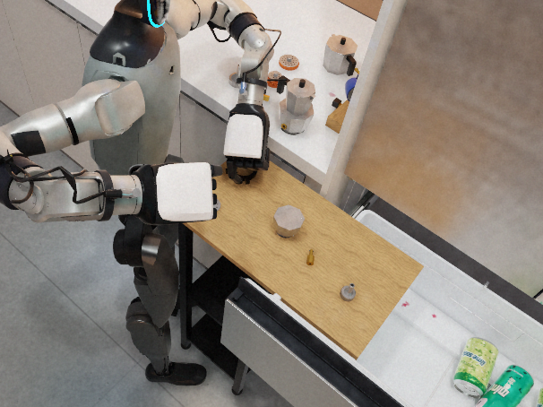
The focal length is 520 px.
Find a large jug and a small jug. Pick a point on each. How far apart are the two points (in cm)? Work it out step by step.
Large jug: at (335, 46), depth: about 128.4 cm
Small jug: at (297, 90), depth: about 109.1 cm
Gap in the image plane: about 18.8 cm
Depth gap = 128.4 - 109.1 = 19.3 cm
Straight-line distance = sqrt(gap in the image plane^2 + depth gap^2) = sqrt(18.8^2 + 19.3^2) = 26.9 cm
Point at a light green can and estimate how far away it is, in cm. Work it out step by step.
Location: (473, 377)
Edges: (466, 395), (484, 339)
Size in the image = sqrt((484 - 466)^2 + (395 - 339)^2) = 59 px
True size: about 12.6 cm
Depth = focal length * true size / size in the image = 520 * 12.6 / 59 = 111.1 cm
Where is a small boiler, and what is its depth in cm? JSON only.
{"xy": [292, 220], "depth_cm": 105.0}
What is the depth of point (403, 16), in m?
0.82
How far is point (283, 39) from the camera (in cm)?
139.4
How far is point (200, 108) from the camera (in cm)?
130.3
